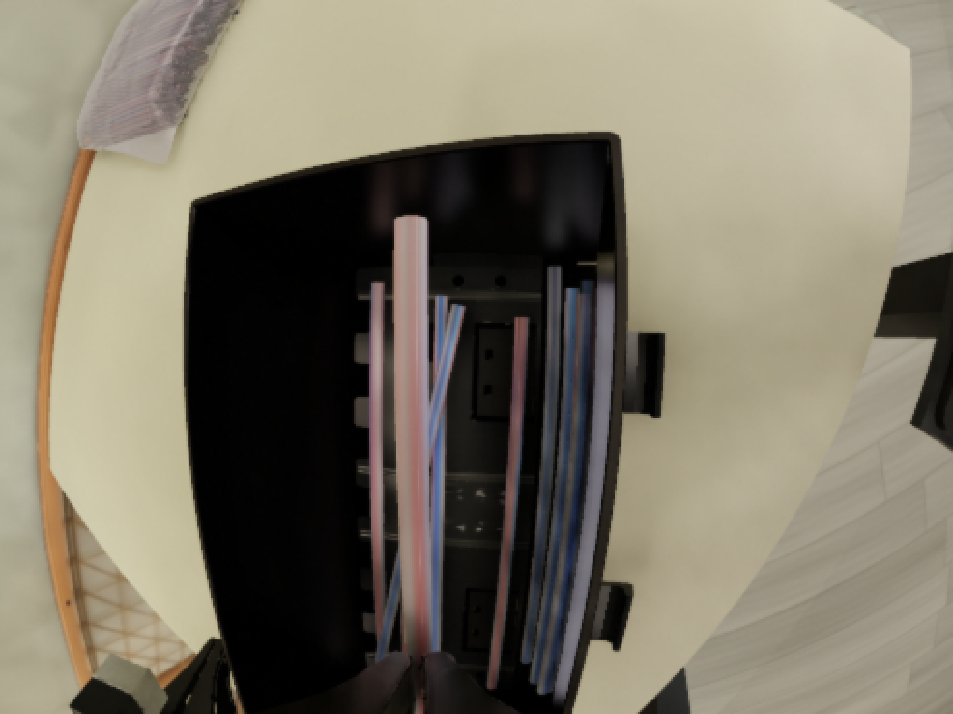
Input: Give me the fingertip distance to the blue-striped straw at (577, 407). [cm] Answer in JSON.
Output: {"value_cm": 11.2}
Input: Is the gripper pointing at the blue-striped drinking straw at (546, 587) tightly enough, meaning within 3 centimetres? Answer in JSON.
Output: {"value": false}
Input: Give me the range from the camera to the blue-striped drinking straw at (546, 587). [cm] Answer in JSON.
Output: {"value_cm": 17.6}
